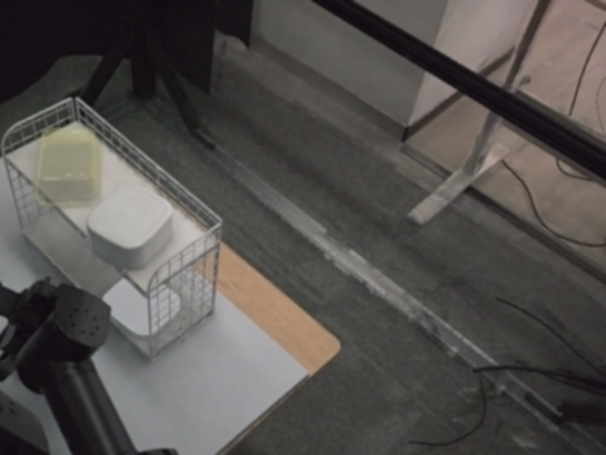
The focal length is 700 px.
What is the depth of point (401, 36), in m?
1.613
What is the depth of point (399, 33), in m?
1.615
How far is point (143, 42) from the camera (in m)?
2.399
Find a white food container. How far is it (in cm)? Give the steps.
Location: (133, 237)
Edges: (98, 259), (161, 197)
Apparent size = √((161 − 98)² + (259 − 197)²) = 88 px
Physical size ≈ 13.8 cm
Distance = focal length × physical size ÷ apparent size = 700 × 13.8 ÷ 88 = 109.8 cm
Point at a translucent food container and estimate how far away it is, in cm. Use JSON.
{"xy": [81, 171], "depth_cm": 114.8}
